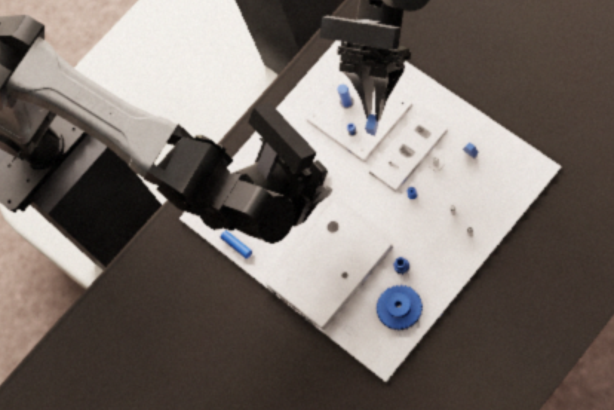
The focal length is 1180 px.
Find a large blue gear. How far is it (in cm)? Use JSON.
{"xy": [387, 317], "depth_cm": 157.3}
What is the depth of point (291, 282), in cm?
160.3
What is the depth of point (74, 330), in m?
1.645
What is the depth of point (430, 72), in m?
1.702
